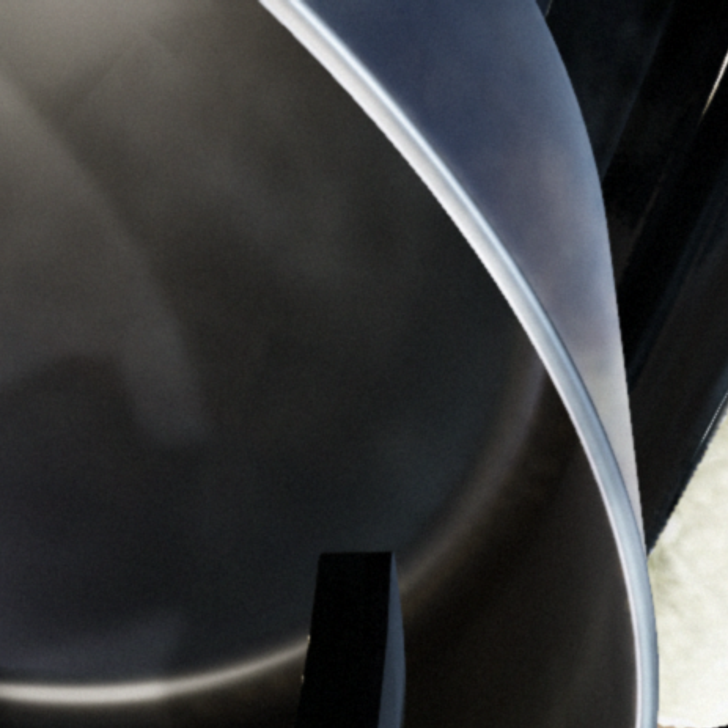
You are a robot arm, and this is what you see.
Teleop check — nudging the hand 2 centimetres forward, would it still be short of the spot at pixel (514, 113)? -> No.
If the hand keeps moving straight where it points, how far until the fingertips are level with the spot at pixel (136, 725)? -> The spot at pixel (136, 725) is 6.2 centimetres ahead.
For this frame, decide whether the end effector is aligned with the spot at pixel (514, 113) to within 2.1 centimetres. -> No.
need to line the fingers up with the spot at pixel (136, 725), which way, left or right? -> Hmm, left.
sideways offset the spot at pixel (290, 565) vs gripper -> My estimate is 5.1 centimetres to the left.
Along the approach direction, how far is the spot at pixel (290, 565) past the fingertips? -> Close to 6.8 centimetres.
